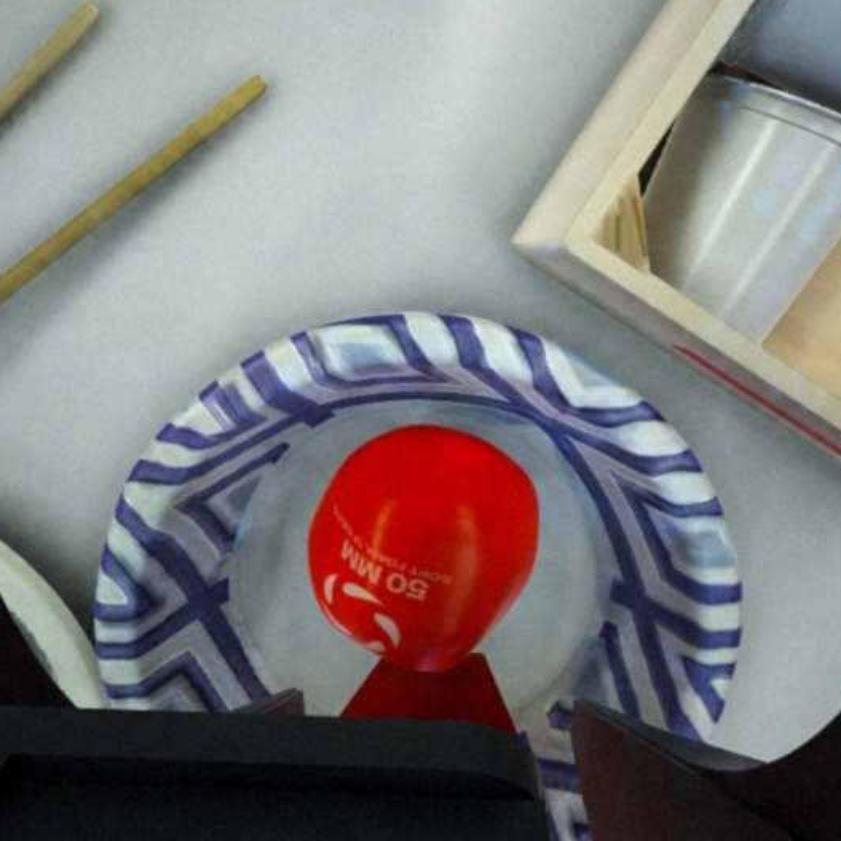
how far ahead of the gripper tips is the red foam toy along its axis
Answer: 10 mm
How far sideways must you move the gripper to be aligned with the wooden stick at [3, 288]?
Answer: 107 mm left
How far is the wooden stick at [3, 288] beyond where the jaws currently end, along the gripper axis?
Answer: 48 mm
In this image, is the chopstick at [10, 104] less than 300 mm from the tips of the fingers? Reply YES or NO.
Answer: YES
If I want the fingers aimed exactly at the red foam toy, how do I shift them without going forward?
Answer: 7 mm left / 34 mm up
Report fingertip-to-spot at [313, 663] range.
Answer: 59 mm
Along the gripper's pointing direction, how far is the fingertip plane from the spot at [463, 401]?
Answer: 50 mm
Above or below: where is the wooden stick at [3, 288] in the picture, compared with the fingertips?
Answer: above
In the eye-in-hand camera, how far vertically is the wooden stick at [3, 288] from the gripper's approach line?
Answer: 80 mm up
